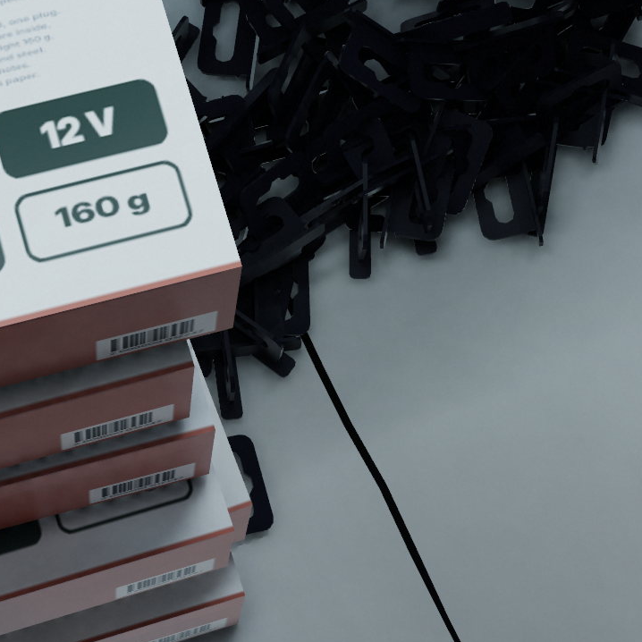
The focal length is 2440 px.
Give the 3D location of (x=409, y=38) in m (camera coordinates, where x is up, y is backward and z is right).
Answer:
(0.116, -0.999, 0.036)

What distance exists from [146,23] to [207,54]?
0.360 meters

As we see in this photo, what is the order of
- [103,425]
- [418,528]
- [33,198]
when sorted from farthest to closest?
1. [418,528]
2. [103,425]
3. [33,198]

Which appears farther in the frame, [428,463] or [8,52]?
[428,463]

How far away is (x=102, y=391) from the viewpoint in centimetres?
70.2

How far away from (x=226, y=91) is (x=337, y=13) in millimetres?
59

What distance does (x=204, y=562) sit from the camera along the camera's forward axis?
0.839m

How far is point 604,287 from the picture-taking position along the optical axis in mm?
1023

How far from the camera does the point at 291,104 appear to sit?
3.347ft

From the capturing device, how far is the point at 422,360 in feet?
3.299

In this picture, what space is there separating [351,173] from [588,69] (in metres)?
0.115

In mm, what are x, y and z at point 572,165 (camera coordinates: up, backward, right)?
(66, -1039, 107)

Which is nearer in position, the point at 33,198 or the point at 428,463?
the point at 33,198

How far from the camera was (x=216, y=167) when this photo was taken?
1.014 metres

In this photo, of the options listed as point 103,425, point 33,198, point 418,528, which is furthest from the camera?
point 418,528

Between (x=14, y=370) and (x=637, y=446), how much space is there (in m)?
0.384

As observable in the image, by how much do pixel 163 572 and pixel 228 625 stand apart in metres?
0.134

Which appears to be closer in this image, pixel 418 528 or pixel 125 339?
pixel 125 339

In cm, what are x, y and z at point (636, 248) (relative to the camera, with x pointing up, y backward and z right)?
(3.1, -102.9, 13.3)

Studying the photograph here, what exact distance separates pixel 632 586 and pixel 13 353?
1.272ft

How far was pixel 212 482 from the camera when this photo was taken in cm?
81.2

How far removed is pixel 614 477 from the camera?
997mm

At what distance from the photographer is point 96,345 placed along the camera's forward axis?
0.687 metres
